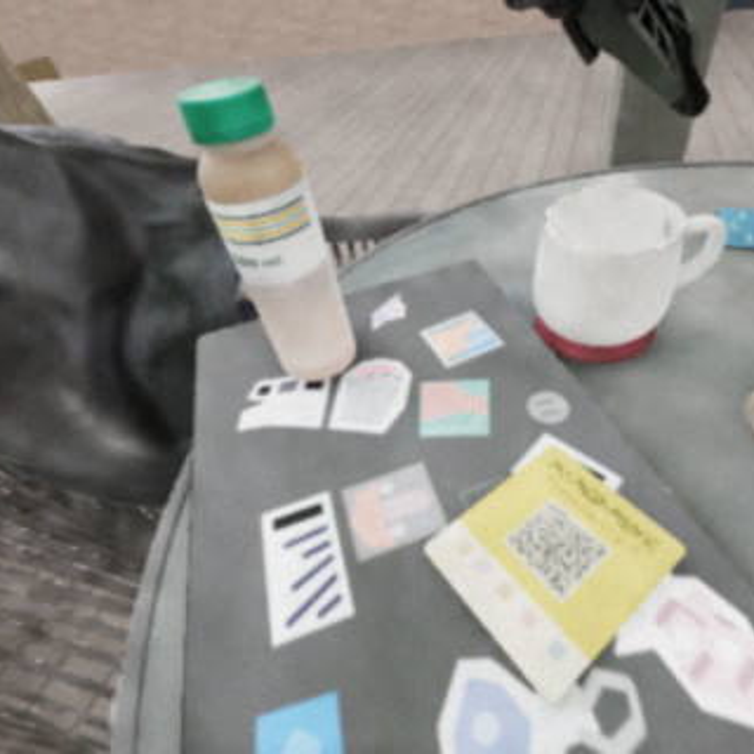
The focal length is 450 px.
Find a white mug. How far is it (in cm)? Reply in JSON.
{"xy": [632, 269], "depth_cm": 27.1}
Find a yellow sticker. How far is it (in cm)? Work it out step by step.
Position in the image: (557, 543)
Endpoints: (486, 629), (608, 488)
Apparent size = sqrt((608 - 486)^2 + (629 - 488)^2) = 186 px
True size ≈ 9.2 cm
Depth = focal length * true size / apparent size = 450 * 9.2 / 186 = 22.3 cm
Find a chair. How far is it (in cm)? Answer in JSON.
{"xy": [69, 526], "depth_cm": 51.4}
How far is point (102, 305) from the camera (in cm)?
41.1
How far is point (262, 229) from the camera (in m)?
0.23
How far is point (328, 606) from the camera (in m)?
0.21
